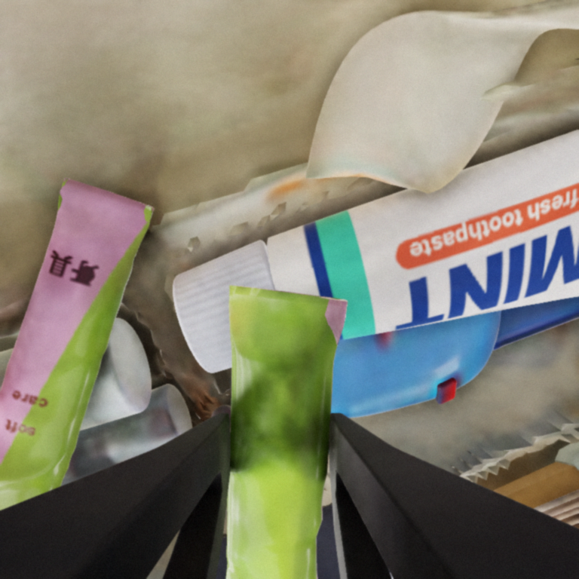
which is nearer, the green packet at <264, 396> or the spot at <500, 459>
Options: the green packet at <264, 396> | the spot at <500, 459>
the green packet at <264, 396>

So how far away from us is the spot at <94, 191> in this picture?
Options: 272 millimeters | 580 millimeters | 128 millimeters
128 millimeters

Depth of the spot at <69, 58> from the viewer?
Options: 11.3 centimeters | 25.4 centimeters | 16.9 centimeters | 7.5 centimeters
11.3 centimeters

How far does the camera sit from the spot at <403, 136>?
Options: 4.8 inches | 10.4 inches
4.8 inches

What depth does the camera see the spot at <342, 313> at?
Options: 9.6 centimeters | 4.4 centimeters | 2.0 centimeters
9.6 centimeters

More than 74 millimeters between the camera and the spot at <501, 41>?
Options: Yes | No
Yes

